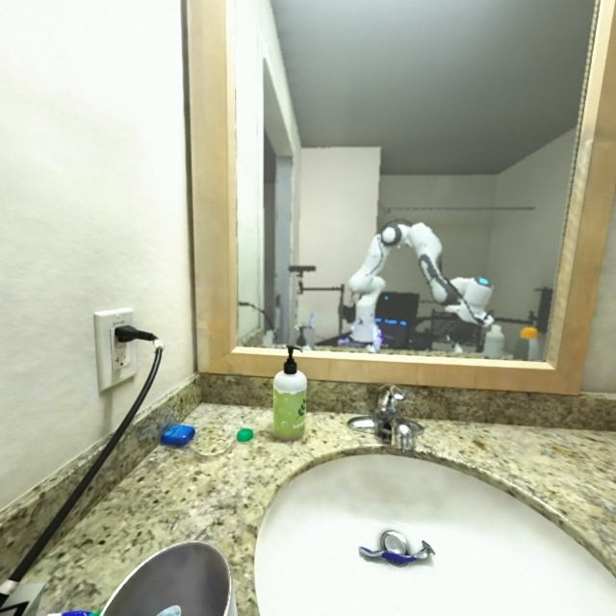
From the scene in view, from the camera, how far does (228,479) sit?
38.7 centimetres

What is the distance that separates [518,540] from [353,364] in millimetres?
373

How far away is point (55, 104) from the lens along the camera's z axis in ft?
0.943

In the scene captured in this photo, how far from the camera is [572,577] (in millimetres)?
330

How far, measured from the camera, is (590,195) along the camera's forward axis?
0.484 m

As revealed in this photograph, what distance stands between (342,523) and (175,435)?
353 millimetres

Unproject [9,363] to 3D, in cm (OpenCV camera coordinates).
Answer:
(-30.8, 5.7, 25.3)

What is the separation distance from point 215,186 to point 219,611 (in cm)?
63.5

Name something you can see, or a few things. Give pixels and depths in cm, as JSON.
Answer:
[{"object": "small blue block", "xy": [178, 431], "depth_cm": 47.0}, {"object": "green soap bottle", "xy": [295, 408], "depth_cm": 47.3}, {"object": "razor", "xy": [425, 551], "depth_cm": 41.5}, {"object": "faucet", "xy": [389, 401], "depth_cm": 49.0}]

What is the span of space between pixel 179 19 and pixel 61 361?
0.695m

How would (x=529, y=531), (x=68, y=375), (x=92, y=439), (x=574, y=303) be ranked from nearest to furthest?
(x=68, y=375), (x=92, y=439), (x=529, y=531), (x=574, y=303)

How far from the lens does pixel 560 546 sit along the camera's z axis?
34.9 cm

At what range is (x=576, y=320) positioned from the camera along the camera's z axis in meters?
0.514

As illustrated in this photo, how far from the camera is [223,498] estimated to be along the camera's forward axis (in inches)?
13.97

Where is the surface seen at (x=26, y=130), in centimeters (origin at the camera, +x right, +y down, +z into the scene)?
(-29.9, -18.9, 26.1)

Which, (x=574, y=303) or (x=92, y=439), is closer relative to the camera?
(x=92, y=439)

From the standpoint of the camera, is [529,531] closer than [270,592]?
No

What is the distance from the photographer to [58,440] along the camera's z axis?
0.303 metres
